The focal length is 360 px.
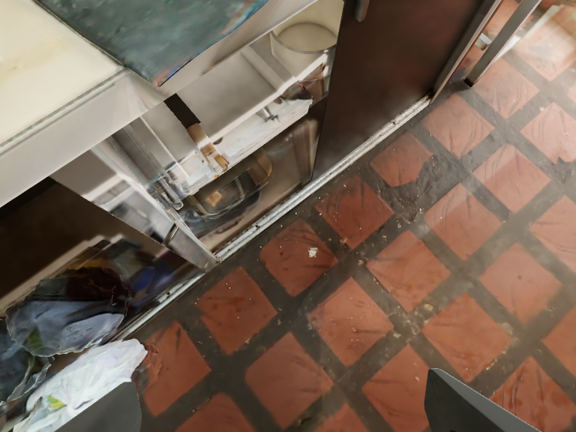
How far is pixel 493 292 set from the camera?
116.8 cm

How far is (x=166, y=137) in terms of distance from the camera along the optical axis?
0.777 meters

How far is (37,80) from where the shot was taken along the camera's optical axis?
0.241 m

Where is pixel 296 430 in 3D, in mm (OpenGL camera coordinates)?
(25, -627, -1052)

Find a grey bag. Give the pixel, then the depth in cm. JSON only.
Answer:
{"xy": [55, 326], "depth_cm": 82.3}

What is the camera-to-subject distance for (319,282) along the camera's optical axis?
1.172 metres

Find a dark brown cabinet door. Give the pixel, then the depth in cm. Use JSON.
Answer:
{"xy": [379, 39], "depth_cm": 71.5}

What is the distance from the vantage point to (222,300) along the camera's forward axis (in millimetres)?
1153

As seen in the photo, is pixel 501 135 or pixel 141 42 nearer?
pixel 141 42

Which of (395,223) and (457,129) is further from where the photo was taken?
(457,129)

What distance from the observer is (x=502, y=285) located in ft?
3.854

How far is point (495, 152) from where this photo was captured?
51.48 inches

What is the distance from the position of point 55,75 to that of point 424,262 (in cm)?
115.7

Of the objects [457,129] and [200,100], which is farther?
[457,129]

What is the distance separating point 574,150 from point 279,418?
137.8cm

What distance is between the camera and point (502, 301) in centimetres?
116.0

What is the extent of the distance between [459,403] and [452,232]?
1.253 metres

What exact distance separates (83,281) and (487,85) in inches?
59.67

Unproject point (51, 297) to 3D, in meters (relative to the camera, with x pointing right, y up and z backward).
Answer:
(-0.550, -0.189, -0.837)
